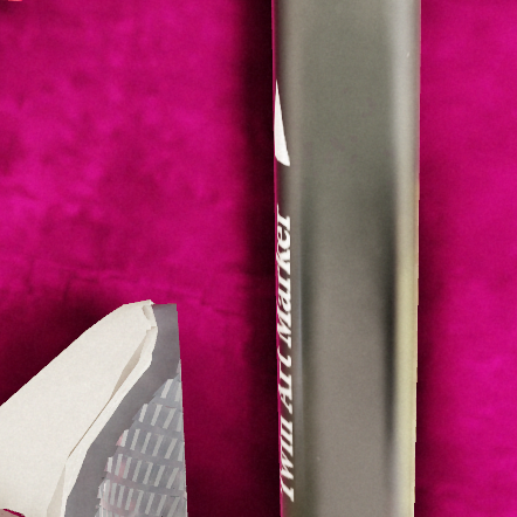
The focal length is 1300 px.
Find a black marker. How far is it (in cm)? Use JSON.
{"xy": [324, 486], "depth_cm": 13.8}
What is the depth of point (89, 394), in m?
0.105
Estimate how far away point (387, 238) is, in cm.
13.1
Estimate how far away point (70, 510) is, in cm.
9.3
